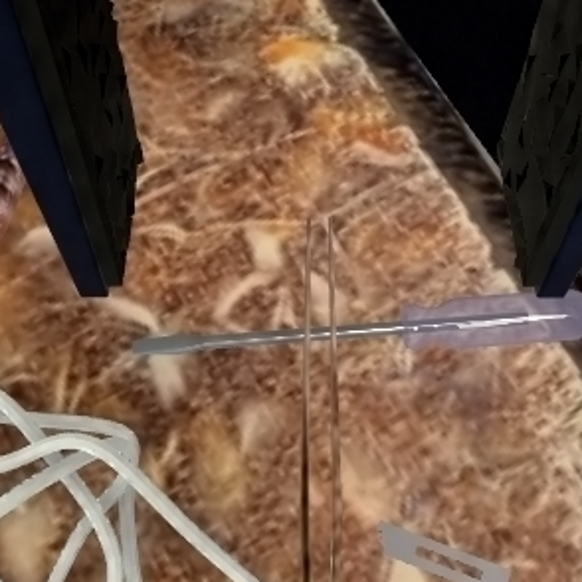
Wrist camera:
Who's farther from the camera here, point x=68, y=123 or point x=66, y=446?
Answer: point x=66, y=446
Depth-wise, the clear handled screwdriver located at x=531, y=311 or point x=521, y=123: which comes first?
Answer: point x=521, y=123
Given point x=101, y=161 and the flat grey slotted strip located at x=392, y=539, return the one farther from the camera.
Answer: flat grey slotted strip located at x=392, y=539
